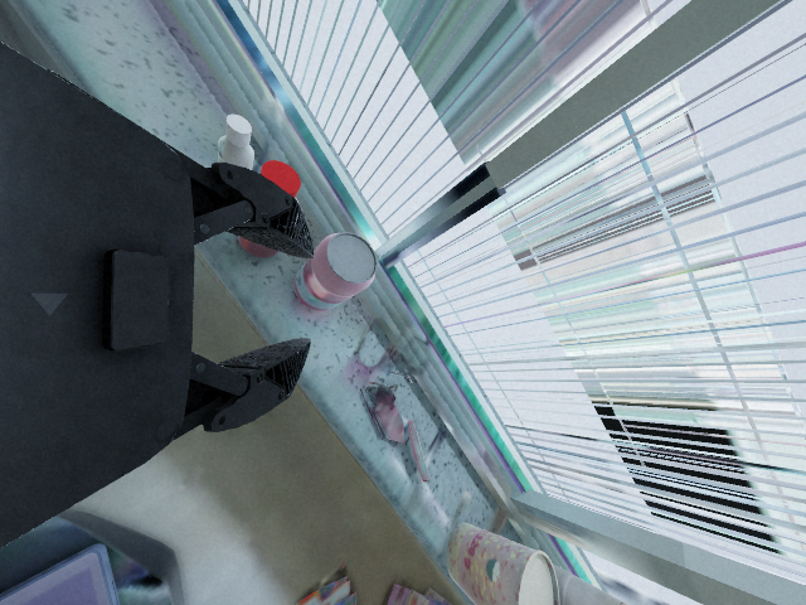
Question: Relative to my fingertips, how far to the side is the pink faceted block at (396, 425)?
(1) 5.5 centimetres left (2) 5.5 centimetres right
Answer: 2

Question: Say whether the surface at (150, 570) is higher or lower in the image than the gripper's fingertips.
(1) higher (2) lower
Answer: 2

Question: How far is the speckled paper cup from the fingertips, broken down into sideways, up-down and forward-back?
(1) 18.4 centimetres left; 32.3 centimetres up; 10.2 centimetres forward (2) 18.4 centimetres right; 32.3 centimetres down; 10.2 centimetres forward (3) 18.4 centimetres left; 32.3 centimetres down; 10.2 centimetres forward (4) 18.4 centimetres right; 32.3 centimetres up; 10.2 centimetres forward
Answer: 2

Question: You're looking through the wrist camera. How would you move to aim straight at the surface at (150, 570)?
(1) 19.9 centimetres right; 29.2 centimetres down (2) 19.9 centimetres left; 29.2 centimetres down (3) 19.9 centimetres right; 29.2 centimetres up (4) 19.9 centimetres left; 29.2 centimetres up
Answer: 2

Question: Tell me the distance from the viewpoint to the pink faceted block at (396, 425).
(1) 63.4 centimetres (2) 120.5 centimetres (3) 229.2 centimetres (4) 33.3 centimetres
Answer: 4

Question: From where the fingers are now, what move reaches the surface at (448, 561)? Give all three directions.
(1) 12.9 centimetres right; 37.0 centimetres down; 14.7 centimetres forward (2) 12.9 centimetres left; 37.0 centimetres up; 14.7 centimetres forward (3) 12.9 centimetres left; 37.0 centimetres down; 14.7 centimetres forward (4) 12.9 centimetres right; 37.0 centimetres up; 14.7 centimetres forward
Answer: 1

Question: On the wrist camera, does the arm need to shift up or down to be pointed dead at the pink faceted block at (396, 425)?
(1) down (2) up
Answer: 1

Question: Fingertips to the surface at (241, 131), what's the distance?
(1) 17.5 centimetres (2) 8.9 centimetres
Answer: 1

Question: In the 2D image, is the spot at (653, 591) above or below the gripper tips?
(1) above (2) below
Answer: 2

